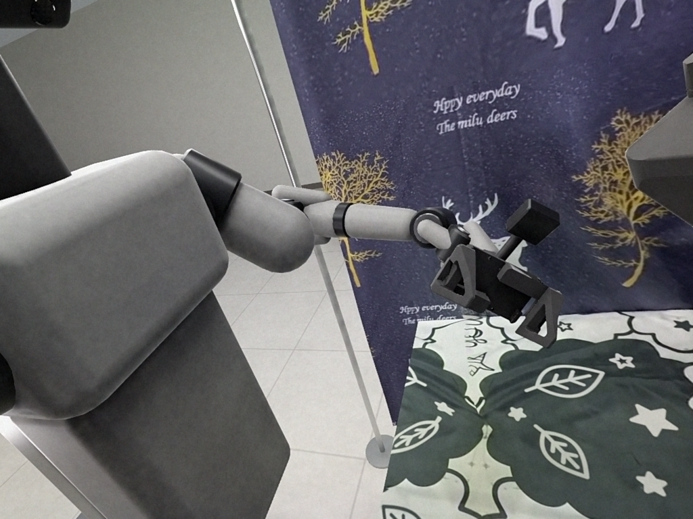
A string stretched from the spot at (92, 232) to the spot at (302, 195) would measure 462mm.
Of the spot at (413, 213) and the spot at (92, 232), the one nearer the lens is the spot at (92, 232).
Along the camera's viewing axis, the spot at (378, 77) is 699mm out.
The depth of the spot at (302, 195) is 677mm.
